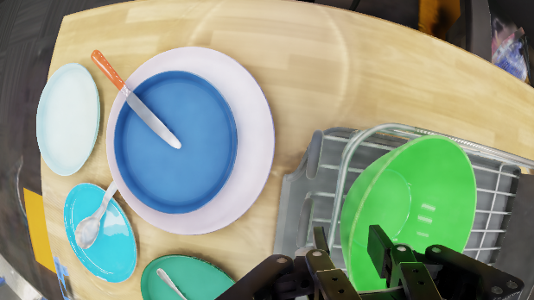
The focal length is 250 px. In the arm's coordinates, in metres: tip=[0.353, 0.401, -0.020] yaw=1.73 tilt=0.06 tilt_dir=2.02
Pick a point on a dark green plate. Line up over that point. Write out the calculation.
Dark green plate: pixel (156, 293)
Spot straight below the gripper: (335, 221)
Gap right in the picture ≈ -0.263 m
Gap up in the picture ≈ -0.176 m
Picture right, in the arm's axes = (cos(yaw), sin(yaw)) = (cos(1.73), sin(1.73)) = (-0.159, 0.987)
Picture up, in the arm's axes = (-sin(yaw), cos(yaw)) = (-0.987, -0.159)
Move = gap right · picture right + gap up · picture up = -0.263 · (-0.159, 0.987) + (-0.176) · (-0.987, -0.159) = (0.216, -0.232) m
Goal = tip + move = (0.353, 0.401) + (0.216, -0.232) = (0.569, 0.169) m
Distance to move = √(0.216² + (-0.232)²) = 0.317 m
Already lined up (within 0.02 m)? 0.317 ≥ 0.02, so no
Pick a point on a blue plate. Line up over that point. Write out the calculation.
Blue plate: pixel (205, 170)
Spot straight below the gripper: (335, 221)
Gap right in the picture ≈ -0.146 m
Gap up in the picture ≈ 0.029 m
Picture right, in the arm's axes = (cos(yaw), sin(yaw)) = (cos(1.73), sin(1.73)) = (-0.159, 0.987)
Picture up, in the arm's axes = (-sin(yaw), cos(yaw)) = (-0.987, -0.159)
Move = gap right · picture right + gap up · picture up = -0.146 · (-0.159, 0.987) + 0.029 · (-0.987, -0.159) = (-0.005, -0.149) m
Goal = tip + move = (0.353, 0.401) + (-0.005, -0.149) = (0.348, 0.252) m
Distance to move = √((-0.005)² + (-0.149)²) = 0.149 m
Already lined up (within 0.02 m)? 0.149 ≥ 0.02, so no
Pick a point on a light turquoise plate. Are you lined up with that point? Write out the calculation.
Light turquoise plate: pixel (72, 135)
Spot straight below the gripper: (335, 221)
Gap right in the picture ≈ -0.401 m
Gap up in the picture ≈ 0.090 m
Picture right, in the arm's axes = (cos(yaw), sin(yaw)) = (cos(1.73), sin(1.73)) = (-0.159, 0.987)
Picture up, in the arm's axes = (-sin(yaw), cos(yaw)) = (-0.987, -0.159)
Move = gap right · picture right + gap up · picture up = -0.401 · (-0.159, 0.987) + 0.090 · (-0.987, -0.159) = (-0.025, -0.410) m
Goal = tip + move = (0.353, 0.401) + (-0.025, -0.410) = (0.328, -0.009) m
Distance to move = √((-0.025)² + (-0.410)²) = 0.411 m
Lined up (within 0.02 m)? 0.411 ≥ 0.02, so no
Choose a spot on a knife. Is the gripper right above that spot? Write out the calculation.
Knife: pixel (171, 138)
Spot straight below the gripper: (335, 221)
Gap right in the picture ≈ -0.191 m
Gap up in the picture ≈ 0.072 m
Picture right, in the arm's axes = (cos(yaw), sin(yaw)) = (cos(1.73), sin(1.73)) = (-0.159, 0.987)
Picture up, in the arm's axes = (-sin(yaw), cos(yaw)) = (-0.987, -0.159)
Move = gap right · picture right + gap up · picture up = -0.191 · (-0.159, 0.987) + 0.072 · (-0.987, -0.159) = (-0.041, -0.200) m
Goal = tip + move = (0.353, 0.401) + (-0.041, -0.200) = (0.312, 0.201) m
Distance to move = √((-0.041)² + (-0.200)²) = 0.204 m
Lined up (within 0.02 m)? 0.204 ≥ 0.02, so no
